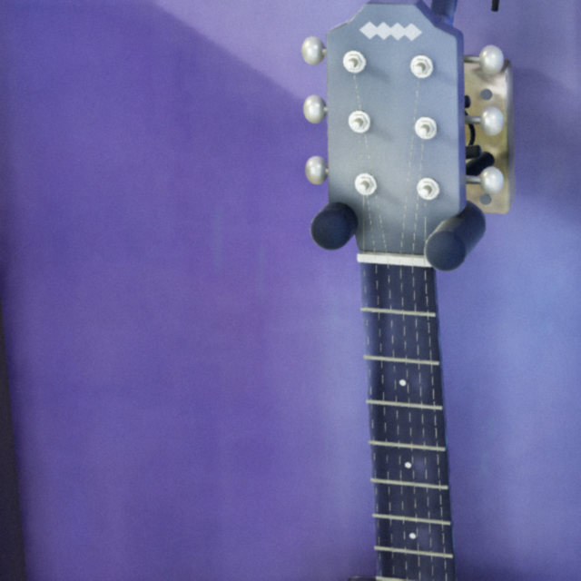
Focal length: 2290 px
how much further is pixel (17, 477) than the acoustic guitar at (391, 150) from the cam
Use a full sentence.
Answer:
In this image, pixel (17, 477) is behind the acoustic guitar at (391, 150) by roughly 0.41 m.
the depth at pixel (418, 421)? Use a full sentence.
Answer:
From the lens, pixel (418, 421) is about 1.36 m away.
camera distance: pixel (497, 84) less than pixel (267, 448)?
Answer:
Yes
Please determine whether pixel (322, 162) is closer to the camera than pixel (205, 527).
Answer:
Yes
Compute the depth of pixel (231, 51) in camera coordinates. Use a full sentence.
Answer:
The camera is separated from pixel (231, 51) by 1.47 m.
Work out how far the acoustic guitar at (391, 150) is from pixel (497, 84). Use a full sentence.
Answer:
The direct distance between the acoustic guitar at (391, 150) and pixel (497, 84) works out to 0.13 m.
How far apart, point to point, are pixel (17, 477) and pixel (418, 421)? Use a full sentence.
Answer:
The 3D distance between pixel (17, 477) and pixel (418, 421) comes to 0.45 m.
